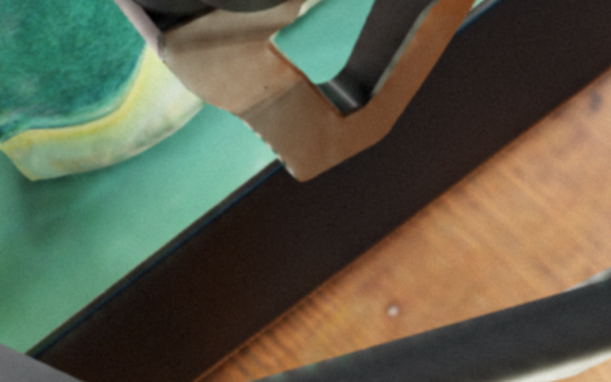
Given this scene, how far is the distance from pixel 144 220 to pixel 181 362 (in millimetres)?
39

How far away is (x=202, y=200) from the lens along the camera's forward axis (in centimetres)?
38.1

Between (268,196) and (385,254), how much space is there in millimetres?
39

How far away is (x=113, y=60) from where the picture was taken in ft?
1.300

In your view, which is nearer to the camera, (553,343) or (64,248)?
(553,343)

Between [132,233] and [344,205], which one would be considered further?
[132,233]

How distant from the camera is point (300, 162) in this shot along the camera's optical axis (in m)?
0.263

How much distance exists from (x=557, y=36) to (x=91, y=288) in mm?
108

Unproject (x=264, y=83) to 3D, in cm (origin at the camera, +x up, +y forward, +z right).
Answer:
(1.3, 22.9, -0.5)

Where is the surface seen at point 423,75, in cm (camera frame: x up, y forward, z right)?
(1.6, 26.3, 1.6)

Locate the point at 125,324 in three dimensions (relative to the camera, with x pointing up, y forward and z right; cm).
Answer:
(-2.3, 33.9, -3.1)

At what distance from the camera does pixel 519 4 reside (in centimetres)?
32.3

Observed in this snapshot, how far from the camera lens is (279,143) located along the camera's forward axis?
252 millimetres

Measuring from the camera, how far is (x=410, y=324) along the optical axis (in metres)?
0.352

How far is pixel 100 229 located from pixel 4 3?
2.06 inches

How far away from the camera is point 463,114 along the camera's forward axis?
1.116 feet

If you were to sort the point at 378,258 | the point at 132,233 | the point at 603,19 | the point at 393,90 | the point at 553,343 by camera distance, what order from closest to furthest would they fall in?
the point at 553,343
the point at 393,90
the point at 603,19
the point at 378,258
the point at 132,233

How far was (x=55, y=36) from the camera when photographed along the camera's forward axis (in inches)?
15.83

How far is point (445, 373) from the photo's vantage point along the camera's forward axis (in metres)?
0.116

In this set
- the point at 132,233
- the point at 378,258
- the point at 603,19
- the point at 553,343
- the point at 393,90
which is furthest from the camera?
the point at 132,233

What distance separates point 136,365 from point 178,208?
43 mm

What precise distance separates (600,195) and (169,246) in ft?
0.253

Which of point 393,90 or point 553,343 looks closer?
point 553,343
